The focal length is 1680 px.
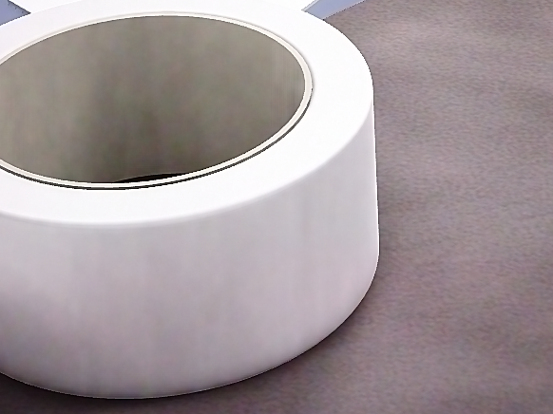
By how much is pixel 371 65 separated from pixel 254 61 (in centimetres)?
8.0

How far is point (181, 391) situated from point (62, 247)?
0.045m

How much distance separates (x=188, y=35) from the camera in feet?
1.383

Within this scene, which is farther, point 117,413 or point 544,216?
point 544,216

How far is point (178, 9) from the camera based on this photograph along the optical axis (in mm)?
422

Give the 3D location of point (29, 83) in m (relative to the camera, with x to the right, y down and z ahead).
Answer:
(-0.061, -0.031, 0.415)

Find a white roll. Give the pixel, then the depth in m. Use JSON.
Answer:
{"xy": [273, 85], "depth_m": 0.414}

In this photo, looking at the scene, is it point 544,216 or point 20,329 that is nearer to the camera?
point 20,329

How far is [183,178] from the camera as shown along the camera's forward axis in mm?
356

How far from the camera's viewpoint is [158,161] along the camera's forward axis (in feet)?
1.456

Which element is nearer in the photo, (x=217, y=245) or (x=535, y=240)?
(x=217, y=245)

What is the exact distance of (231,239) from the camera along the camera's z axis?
35.1cm

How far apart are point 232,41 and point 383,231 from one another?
60mm

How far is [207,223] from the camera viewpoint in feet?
1.136

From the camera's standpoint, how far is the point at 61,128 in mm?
428

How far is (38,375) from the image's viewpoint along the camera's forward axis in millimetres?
372

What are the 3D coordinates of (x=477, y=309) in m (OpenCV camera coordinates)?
(0.047, 0.024, 0.388)
